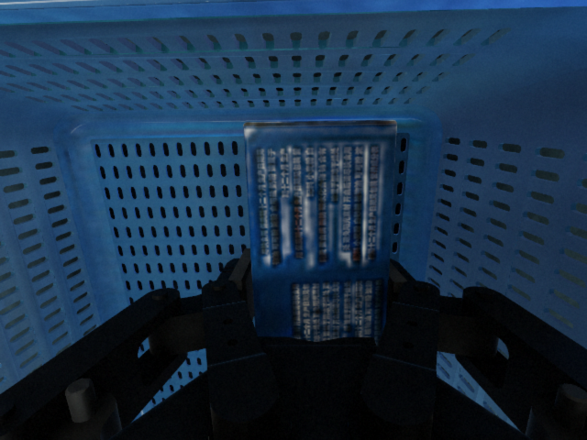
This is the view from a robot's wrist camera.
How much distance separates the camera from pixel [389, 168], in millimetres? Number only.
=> 105
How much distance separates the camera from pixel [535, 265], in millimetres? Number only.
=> 118
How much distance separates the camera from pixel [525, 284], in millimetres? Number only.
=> 123
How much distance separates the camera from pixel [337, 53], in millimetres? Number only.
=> 94
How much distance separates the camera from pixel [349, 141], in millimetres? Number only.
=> 102
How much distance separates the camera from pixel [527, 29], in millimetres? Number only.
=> 80
